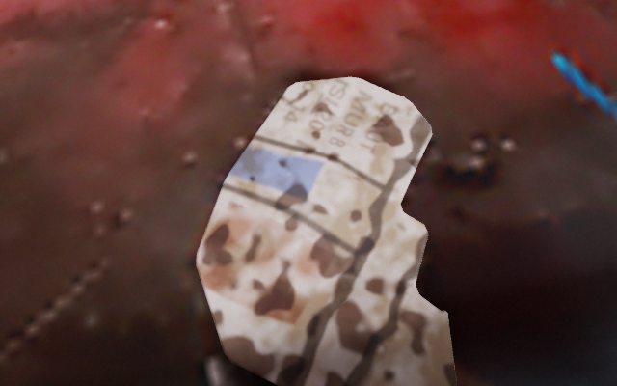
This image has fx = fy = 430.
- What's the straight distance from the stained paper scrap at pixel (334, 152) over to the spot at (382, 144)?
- 1.7 centimetres
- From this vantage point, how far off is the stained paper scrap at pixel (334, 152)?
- 14.4 centimetres
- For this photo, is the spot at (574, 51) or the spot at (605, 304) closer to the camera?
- the spot at (605, 304)
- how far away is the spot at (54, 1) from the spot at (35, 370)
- 14.6 centimetres
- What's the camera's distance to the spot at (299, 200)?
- 14.0 centimetres
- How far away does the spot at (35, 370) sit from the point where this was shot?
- 13.4 centimetres
